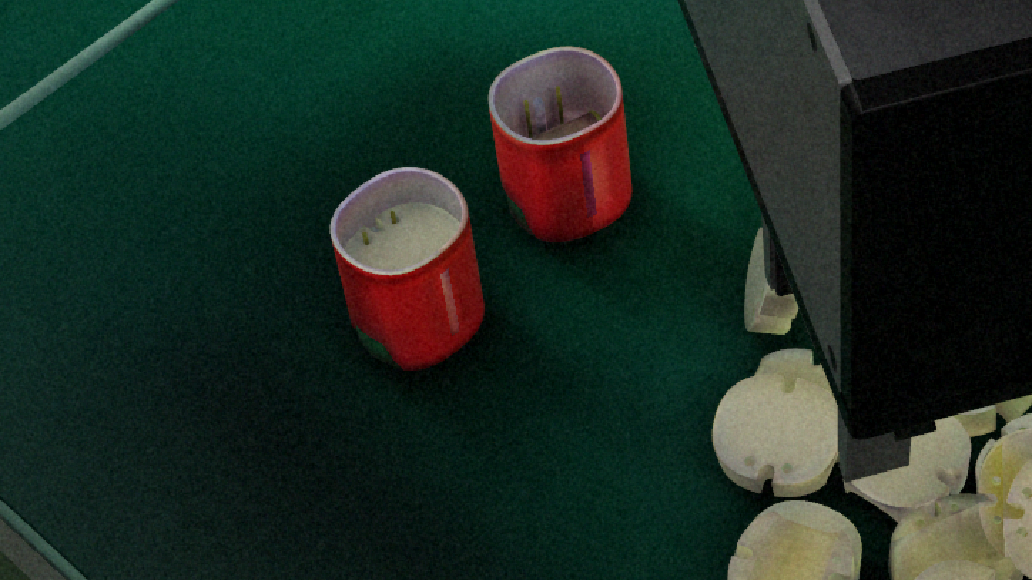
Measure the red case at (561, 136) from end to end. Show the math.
Physical size ≈ 4.5 cm
Opposite edges: (547, 49), (578, 239)
Apparent size = √((578 − 547)² + (239 − 49)²) = 193 px
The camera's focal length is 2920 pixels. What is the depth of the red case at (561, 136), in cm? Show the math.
Distance from the camera = focal length × physical size / apparent size = 2920 × 4.5 / 193 = 68.1 cm
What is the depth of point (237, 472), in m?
0.641
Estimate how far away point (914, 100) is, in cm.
41.0
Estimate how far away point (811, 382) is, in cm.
63.4
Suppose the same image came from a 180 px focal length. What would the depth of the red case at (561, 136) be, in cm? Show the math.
Distance from the camera = focal length × physical size / apparent size = 180 × 4.5 / 193 = 4.2 cm
